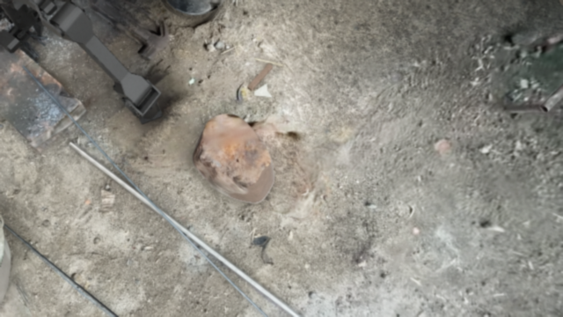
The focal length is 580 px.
Along the viewing direction, how far away is the spot at pixel x=59, y=113? Roughly is fine.
The camera sees the spot at pixel x=59, y=113 at a depth of 1.6 m.

Determine whether the rectangular block at x=17, y=97 is positioned at a distance of less than 3 m from the camera. Answer yes or no.
yes

The reddish-brown strip at x=266, y=70 is how far from the camera? Roughly is fine.
Relative to the camera, the reddish-brown strip at x=266, y=70 sits at a depth of 1.7 m.

How far away from the viewer does the shiny steel tube at x=232, y=268 sit? Roughly is fine.
Along the camera's viewing axis, the shiny steel tube at x=232, y=268 is 1.5 m out.

how far the spot at pixel x=59, y=113 from the reddish-brown strip at x=266, y=70
Roughly is fine.
The segment joining the spot at pixel x=59, y=113 and the reddish-brown strip at x=266, y=70 has a length of 0.6 m.

